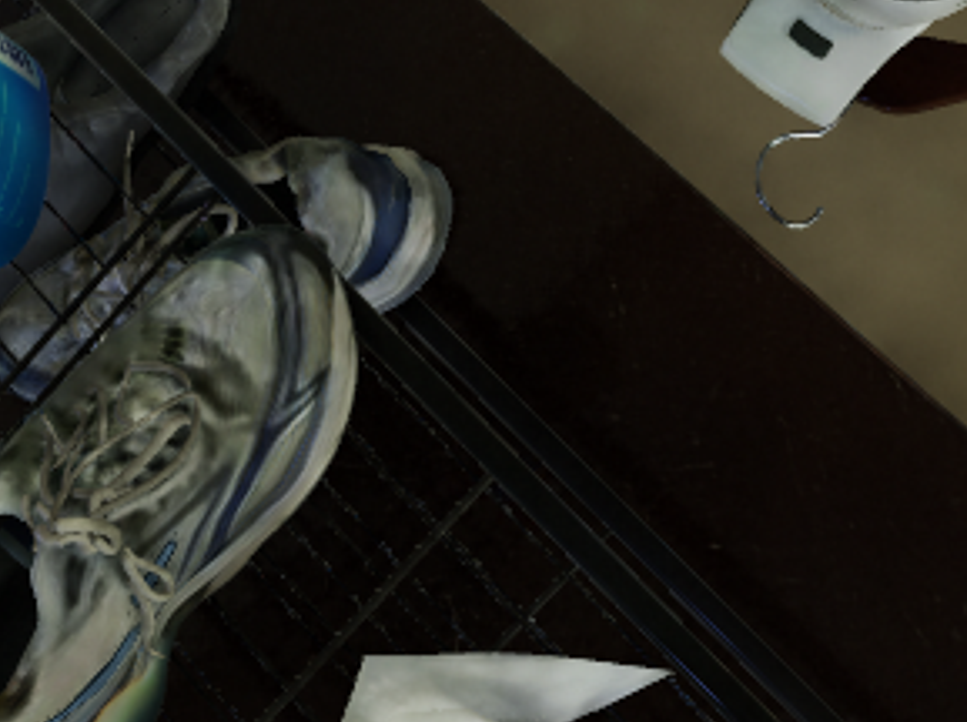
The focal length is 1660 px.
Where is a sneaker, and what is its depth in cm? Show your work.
Location: (61, 706)
Endpoints: (2, 438), (223, 583)
Size in the image = sqrt((223 - 2)^2 + (583 - 438)^2) = 264 px
True size ≈ 10.7 cm
Distance = focal length * true size / size in the image = 1660 * 10.7 / 264 = 67.3 cm
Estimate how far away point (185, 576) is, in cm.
67.2
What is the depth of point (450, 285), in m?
1.036
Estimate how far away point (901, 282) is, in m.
1.065
